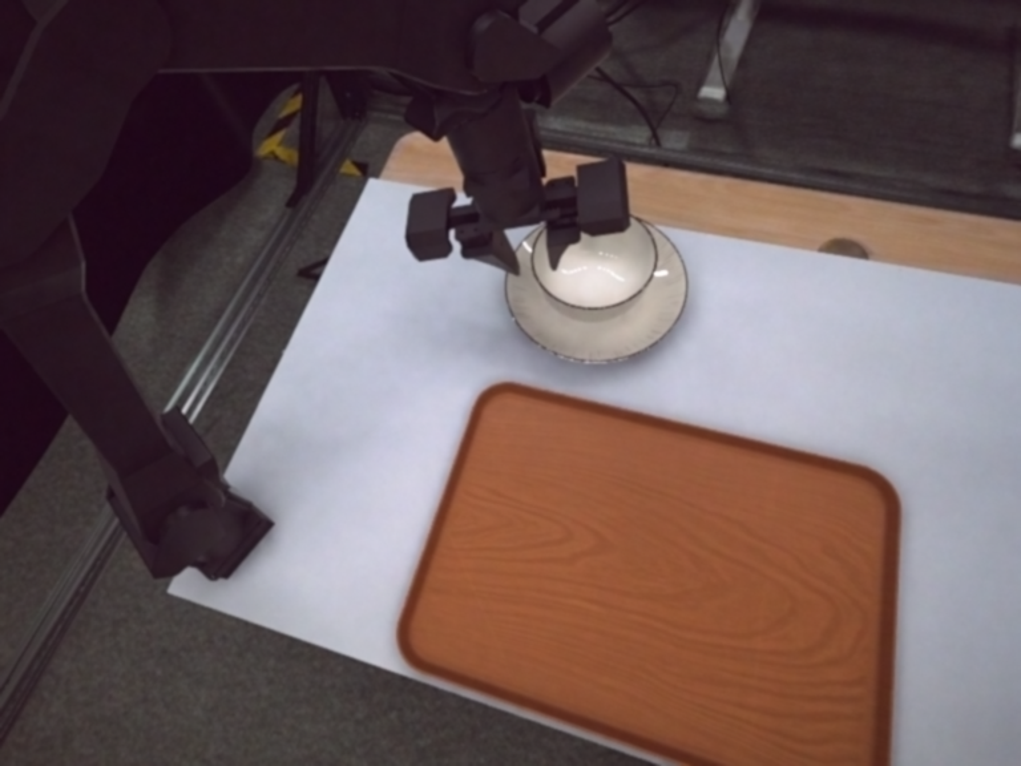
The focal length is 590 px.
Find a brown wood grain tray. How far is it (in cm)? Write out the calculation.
Pixel: (652, 608)
Endpoints: (428, 533), (895, 644)
Apparent size = √((895 - 428)² + (644 - 533)²) = 480 px
True size ≈ 38.2 cm
Distance from the camera = focal length · true size / apparent size = 590 · 38.2 / 480 = 47.0 cm
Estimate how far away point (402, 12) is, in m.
0.29
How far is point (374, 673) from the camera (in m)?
1.07
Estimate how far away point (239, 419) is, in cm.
130.8
